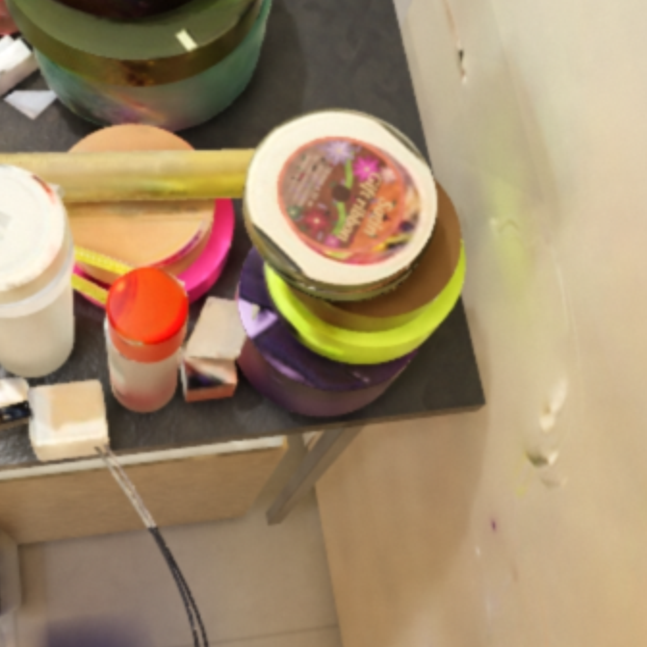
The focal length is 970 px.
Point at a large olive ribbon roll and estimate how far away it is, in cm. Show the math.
Position in the image: (156, 39)
Opposite edges: (19, 29), (250, 29)
Size in the image = 250 - 19 = 231 px
Actual size: about 18.9 cm
Distance from the camera = focal length * actual size / size in the image = 970 * 18.9 / 231 = 79.4 cm
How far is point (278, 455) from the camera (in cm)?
120.3
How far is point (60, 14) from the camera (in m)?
0.767
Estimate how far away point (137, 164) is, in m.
0.774
